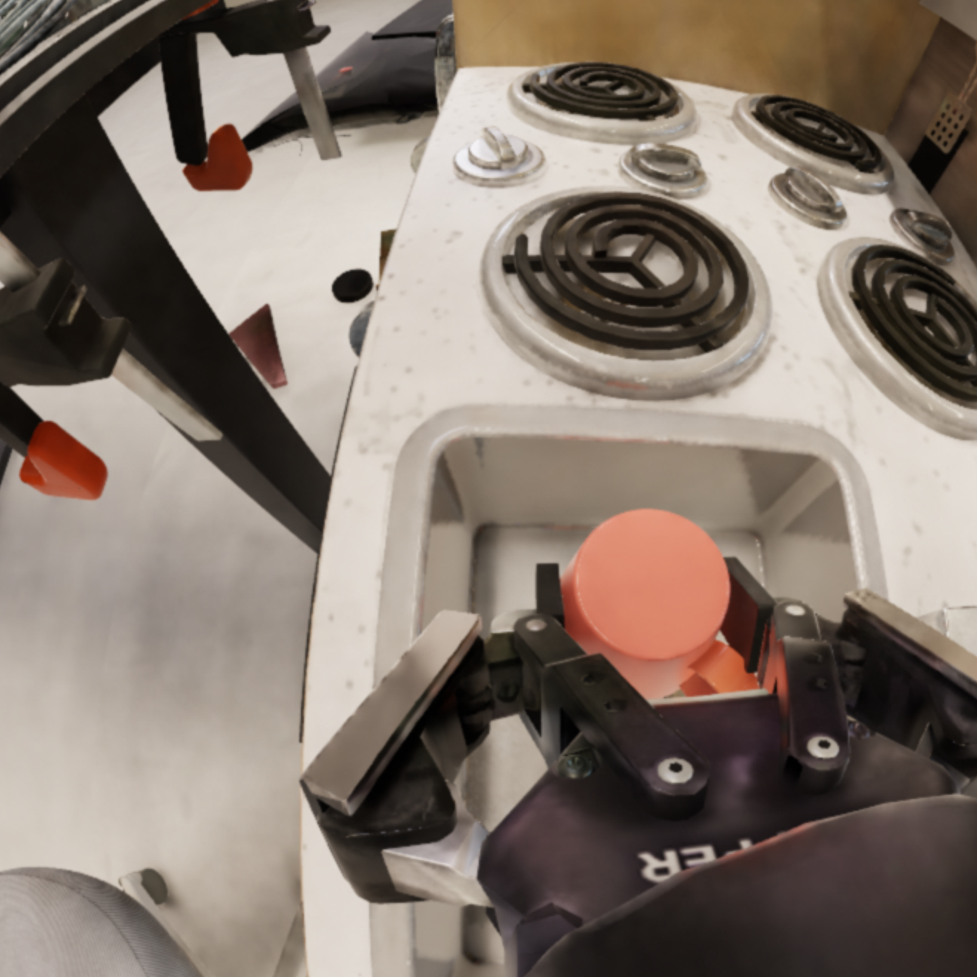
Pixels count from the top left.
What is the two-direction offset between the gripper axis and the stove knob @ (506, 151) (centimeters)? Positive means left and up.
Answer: [4.8, 18.4]
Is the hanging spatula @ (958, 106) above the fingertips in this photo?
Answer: Yes
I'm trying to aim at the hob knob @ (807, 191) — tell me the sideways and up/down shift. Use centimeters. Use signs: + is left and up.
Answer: [-12.9, 18.0]
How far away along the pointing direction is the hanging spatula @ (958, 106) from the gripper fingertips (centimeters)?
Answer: 10.1
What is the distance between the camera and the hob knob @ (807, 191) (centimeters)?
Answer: 24.3
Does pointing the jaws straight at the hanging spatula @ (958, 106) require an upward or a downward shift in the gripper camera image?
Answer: up
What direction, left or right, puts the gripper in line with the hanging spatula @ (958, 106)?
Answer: right
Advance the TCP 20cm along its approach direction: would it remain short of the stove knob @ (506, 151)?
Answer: No
